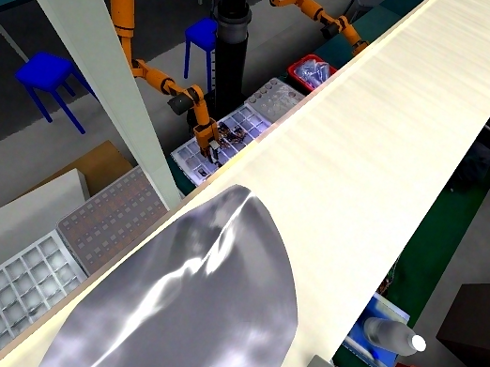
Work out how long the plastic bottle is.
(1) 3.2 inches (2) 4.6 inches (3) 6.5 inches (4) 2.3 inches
(3)
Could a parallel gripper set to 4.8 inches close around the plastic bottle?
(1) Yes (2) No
(1)
